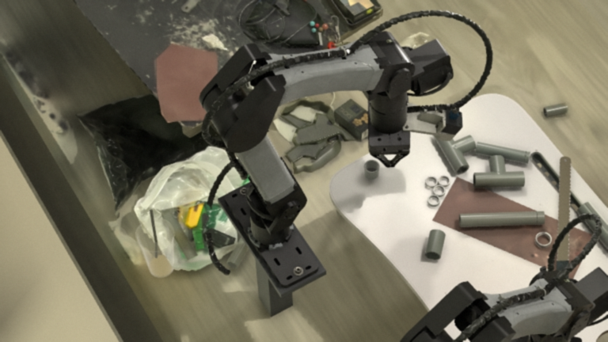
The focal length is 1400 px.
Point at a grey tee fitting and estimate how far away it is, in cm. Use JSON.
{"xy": [479, 182], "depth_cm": 230.4}
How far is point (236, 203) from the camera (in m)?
2.303
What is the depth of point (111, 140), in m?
2.598
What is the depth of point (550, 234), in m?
2.274
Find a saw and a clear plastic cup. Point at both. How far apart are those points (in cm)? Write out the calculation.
Saw: at (563, 166), depth: about 234.3 cm
Clear plastic cup: at (153, 231), depth: about 239.8 cm
Gap in the image plane: about 70.1 cm
Depth gap = 239.8 - 234.3 = 5.5 cm
Straight-line distance = sqrt(gap in the image plane^2 + depth gap^2) = sqrt(70.1^2 + 5.5^2) = 70.3 cm
